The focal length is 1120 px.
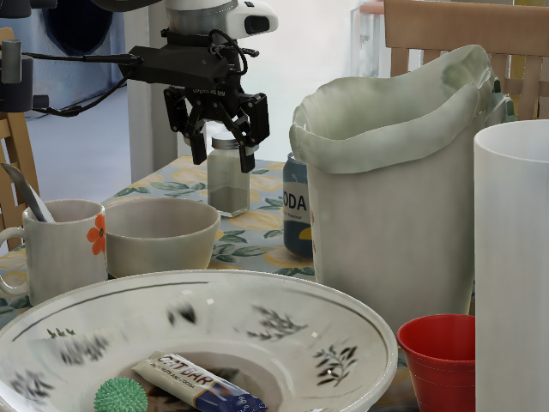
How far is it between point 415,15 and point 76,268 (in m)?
1.06

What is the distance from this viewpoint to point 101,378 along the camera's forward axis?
958 millimetres

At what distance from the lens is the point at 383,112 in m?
1.20

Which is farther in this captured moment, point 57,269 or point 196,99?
point 196,99

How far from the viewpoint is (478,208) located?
0.69 meters

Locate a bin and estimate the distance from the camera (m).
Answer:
(388, 117), 1.198 m

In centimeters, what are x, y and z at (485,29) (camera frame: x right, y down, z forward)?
(36.8, -30.8, 196.4)

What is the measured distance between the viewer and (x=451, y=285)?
3.374ft

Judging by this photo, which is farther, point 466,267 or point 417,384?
point 466,267

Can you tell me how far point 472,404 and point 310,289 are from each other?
0.644 ft

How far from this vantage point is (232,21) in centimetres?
132.1

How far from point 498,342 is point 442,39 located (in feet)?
4.44

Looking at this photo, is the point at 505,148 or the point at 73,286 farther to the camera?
the point at 73,286

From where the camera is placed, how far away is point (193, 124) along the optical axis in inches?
55.60

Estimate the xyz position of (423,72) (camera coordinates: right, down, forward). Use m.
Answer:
(0.158, -0.141, 1.189)

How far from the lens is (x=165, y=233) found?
1309mm

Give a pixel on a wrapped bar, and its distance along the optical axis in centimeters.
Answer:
(152, 369), 95.5 centimeters

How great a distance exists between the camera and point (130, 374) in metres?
0.97

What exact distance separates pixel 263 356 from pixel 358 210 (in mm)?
153

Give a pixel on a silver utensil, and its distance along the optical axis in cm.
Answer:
(20, 184), 108.2 cm
